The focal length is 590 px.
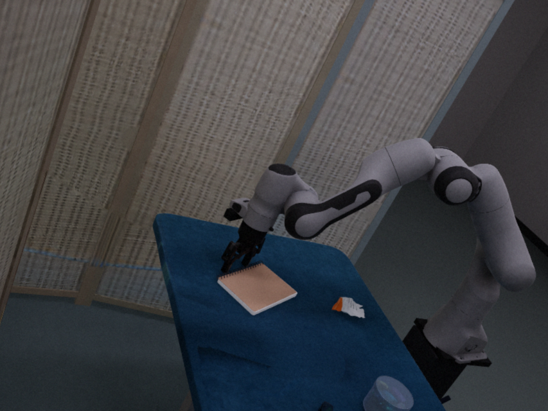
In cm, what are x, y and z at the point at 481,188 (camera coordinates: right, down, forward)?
(54.0, -4.4, 153.2)

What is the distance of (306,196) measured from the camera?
5.001 ft

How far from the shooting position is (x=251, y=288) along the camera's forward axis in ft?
5.29

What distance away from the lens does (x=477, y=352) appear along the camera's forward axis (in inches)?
71.56

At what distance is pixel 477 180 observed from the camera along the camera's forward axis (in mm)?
1490

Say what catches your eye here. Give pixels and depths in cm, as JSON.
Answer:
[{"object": "brown spiral notebook", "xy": [251, 290], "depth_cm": 160.1}, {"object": "crumpled wrapper", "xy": [354, 307], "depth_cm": 171.1}]

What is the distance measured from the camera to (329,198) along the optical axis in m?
1.48

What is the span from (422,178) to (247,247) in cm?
50.3

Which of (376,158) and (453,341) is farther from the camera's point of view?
(453,341)

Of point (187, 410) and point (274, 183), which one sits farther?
point (187, 410)

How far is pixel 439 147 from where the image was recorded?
1598 millimetres

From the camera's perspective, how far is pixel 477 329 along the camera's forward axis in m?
1.75

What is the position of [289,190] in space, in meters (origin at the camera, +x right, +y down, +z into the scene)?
(0.040, -0.039, 1.538)

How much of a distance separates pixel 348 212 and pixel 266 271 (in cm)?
35.4

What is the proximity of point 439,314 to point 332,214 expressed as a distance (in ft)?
1.85

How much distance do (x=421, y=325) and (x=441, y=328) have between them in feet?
0.26

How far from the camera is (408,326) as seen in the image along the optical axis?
132.22 inches

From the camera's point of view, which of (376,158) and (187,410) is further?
(187,410)
